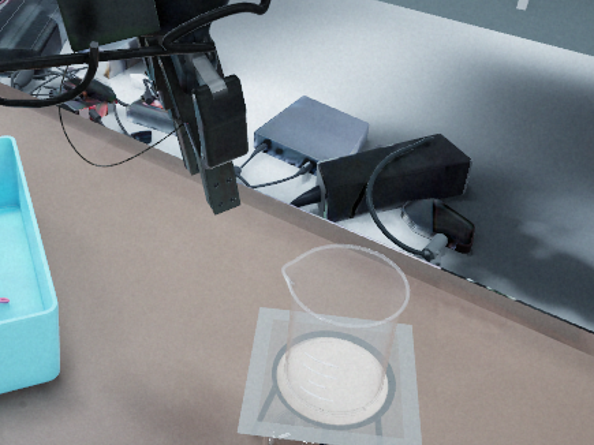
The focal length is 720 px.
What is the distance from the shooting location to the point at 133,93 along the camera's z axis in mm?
1179

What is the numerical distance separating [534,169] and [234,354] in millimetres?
579

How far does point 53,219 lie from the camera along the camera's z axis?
2.877ft

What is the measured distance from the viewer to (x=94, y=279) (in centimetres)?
79.8

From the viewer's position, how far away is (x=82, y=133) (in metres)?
1.03

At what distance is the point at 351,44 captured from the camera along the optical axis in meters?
1.39

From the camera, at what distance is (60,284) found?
0.79 meters

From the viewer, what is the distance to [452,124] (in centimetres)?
117.4

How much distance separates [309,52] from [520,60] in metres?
0.39

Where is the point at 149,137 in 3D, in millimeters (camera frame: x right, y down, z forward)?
(-219, -127, 1056)

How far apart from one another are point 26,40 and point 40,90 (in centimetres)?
10.0

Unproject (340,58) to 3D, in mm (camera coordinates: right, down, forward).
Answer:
(79, -302, 1340)

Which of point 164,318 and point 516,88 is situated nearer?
point 164,318

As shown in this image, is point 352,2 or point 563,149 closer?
point 563,149

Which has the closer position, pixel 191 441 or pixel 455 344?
pixel 191 441

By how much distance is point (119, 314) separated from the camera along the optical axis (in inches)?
29.84

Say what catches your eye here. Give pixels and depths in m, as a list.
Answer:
- clear glass cup (325, 331): 0.477 m
- wire gauze (266, 376): 0.551 m
- adapter (432, 214): 0.956 m

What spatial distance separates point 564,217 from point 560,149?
179 millimetres
